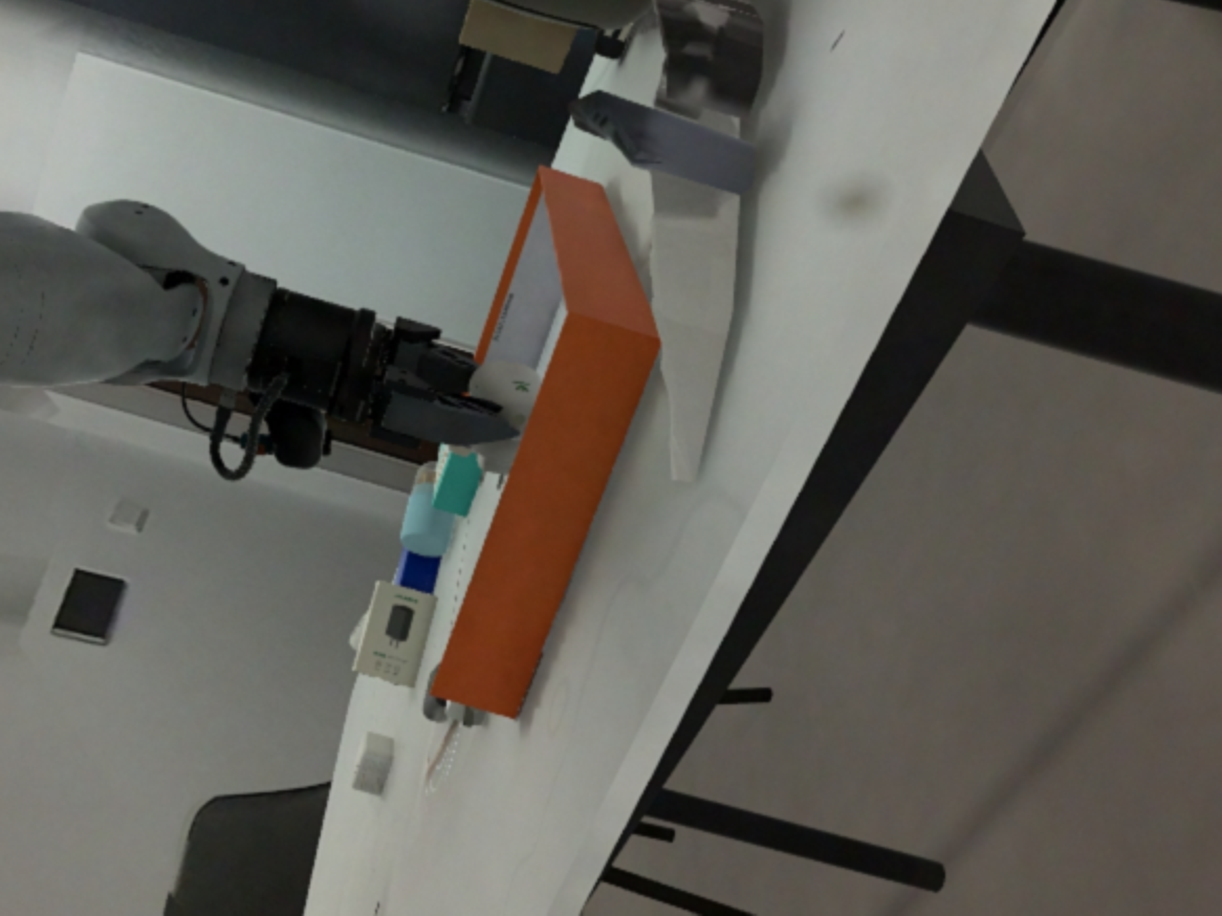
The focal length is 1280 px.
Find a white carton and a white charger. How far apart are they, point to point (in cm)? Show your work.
White carton: pixel (390, 627), depth ~ 108.3 cm
White charger: pixel (372, 747), depth ~ 107.3 cm
Difference in the image plane ~ 9.9 cm
Depth difference = 108.3 - 107.3 = 1.0 cm
Distance = sqrt(difference in the image plane**2 + depth difference**2) = sqrt(9.9**2 + 1.0**2) = 10.0 cm
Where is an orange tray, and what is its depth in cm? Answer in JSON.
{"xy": [543, 304], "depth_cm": 91.3}
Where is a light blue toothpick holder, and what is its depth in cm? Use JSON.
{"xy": [432, 535], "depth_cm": 110.5}
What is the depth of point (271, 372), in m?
0.791
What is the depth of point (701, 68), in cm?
56.1
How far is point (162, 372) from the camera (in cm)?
80.8
